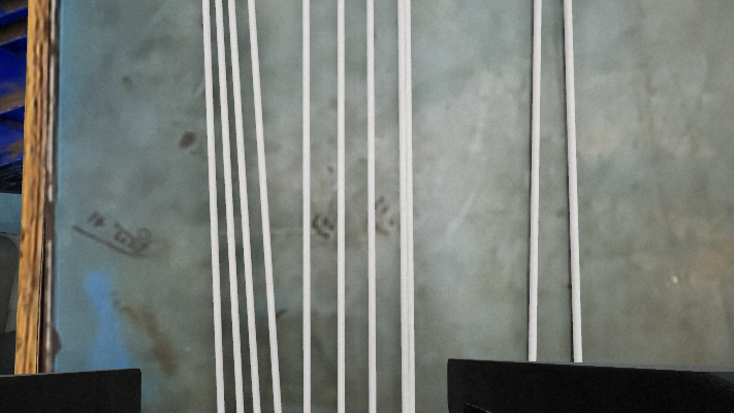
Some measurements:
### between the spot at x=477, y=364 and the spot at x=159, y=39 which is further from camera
the spot at x=159, y=39

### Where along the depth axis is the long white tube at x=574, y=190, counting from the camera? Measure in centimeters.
12.4 cm

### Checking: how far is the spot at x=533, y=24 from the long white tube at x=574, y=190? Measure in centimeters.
6.3 cm

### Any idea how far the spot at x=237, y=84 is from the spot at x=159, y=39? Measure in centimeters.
3.6 cm

